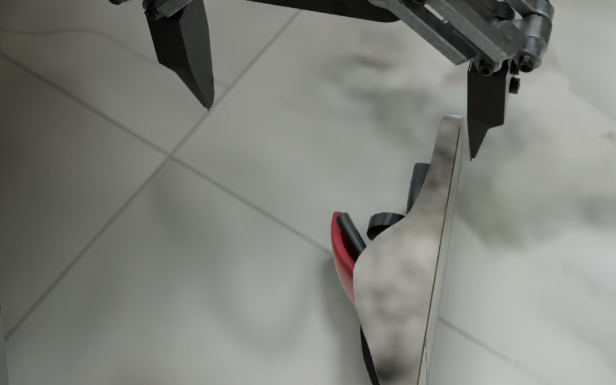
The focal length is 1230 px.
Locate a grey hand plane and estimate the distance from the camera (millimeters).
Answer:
(389,289), 555 millimeters

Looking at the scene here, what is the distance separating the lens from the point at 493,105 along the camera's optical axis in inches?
16.18

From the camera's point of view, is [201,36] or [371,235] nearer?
[201,36]

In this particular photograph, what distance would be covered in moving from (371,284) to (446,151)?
0.268ft

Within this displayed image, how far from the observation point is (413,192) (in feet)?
1.971

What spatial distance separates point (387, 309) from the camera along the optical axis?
1.806ft

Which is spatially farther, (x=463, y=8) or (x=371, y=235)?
(x=371, y=235)

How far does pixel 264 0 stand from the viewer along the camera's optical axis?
1.304 feet

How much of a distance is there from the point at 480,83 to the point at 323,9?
58 millimetres

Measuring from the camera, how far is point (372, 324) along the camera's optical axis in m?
0.547

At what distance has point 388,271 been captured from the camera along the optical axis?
1.838 feet

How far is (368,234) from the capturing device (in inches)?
23.73

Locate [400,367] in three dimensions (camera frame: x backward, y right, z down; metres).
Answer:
(-0.536, 0.041, 0.076)

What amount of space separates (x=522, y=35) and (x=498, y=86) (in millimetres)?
25

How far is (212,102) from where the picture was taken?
47.8 cm

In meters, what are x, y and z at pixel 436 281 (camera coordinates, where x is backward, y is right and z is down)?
(-0.565, 0.059, 0.041)

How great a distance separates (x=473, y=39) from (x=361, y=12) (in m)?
0.038
